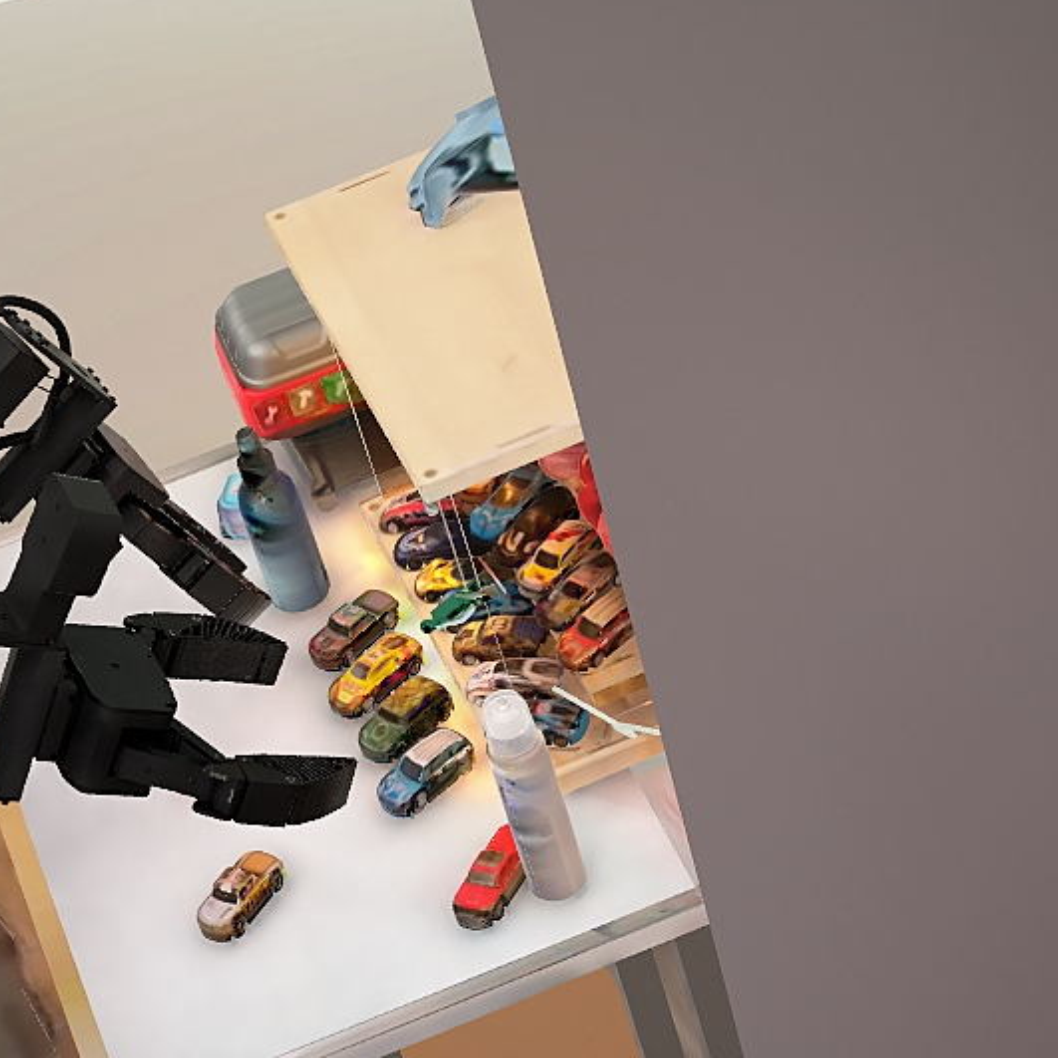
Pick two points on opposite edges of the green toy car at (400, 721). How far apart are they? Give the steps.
Physical size ≈ 6.5 cm
Edges: (362, 753), (444, 685)
Size in the image = √((444 − 362)² + (753 − 685)²) = 107 px
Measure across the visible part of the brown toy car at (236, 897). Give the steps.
Physical size ≈ 6.6 cm
Edges: (205, 937), (272, 854)
Size in the image = √((272 − 205)² + (937 − 854)²) = 107 px
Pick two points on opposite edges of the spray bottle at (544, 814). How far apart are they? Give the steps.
Physical size ≈ 3.3 cm
Edges: (510, 826), (565, 808)
Size in the image = √((565 − 510)² + (826 − 808)²) = 58 px
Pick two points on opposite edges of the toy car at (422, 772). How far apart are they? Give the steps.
Physical size ≈ 6.6 cm
Edges: (380, 806), (466, 738)
Size in the image = √((466 − 380)² + (806 − 738)²) = 110 px
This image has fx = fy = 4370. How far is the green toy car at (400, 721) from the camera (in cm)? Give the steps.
Depth = focal length × physical size ÷ size in the image = 4370 × 6.5 ÷ 107 = 265.5 cm
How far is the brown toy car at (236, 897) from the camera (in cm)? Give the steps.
Depth = focal length × physical size ÷ size in the image = 4370 × 6.6 ÷ 107 = 269.6 cm
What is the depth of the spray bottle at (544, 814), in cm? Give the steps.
Depth = focal length × physical size ÷ size in the image = 4370 × 3.3 ÷ 58 = 248.6 cm
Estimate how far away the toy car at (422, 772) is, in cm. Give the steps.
Depth = focal length × physical size ÷ size in the image = 4370 × 6.6 ÷ 110 = 262.2 cm
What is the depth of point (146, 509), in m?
2.66
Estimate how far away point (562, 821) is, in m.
2.51
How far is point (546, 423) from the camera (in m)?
2.48
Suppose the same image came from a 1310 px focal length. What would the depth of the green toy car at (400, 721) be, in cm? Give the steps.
Depth = focal length × physical size ÷ size in the image = 1310 × 6.5 ÷ 107 = 79.6 cm
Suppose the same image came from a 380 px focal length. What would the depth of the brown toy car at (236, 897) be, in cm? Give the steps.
Depth = focal length × physical size ÷ size in the image = 380 × 6.6 ÷ 107 = 23.4 cm
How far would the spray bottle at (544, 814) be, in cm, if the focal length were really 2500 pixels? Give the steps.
Depth = focal length × physical size ÷ size in the image = 2500 × 3.3 ÷ 58 = 142.2 cm
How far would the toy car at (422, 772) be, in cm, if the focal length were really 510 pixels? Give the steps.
Depth = focal length × physical size ÷ size in the image = 510 × 6.6 ÷ 110 = 30.6 cm
